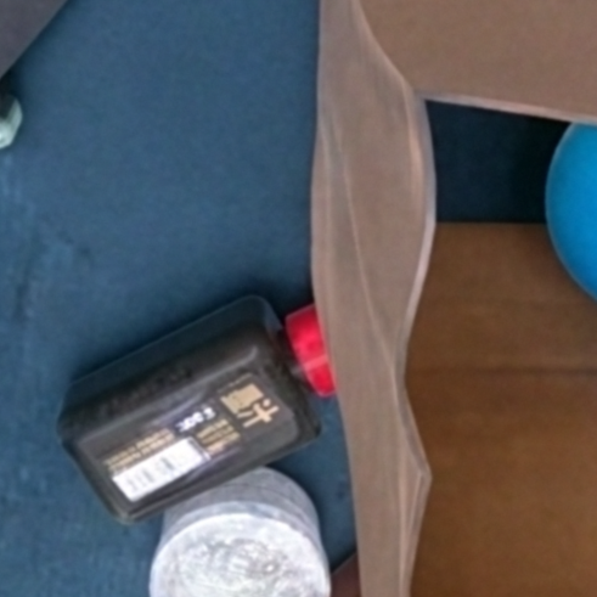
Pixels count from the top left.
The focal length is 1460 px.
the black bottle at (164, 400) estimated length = 7.5 centimetres
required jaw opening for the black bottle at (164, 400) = 4.9 centimetres
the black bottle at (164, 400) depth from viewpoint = 43.3 centimetres
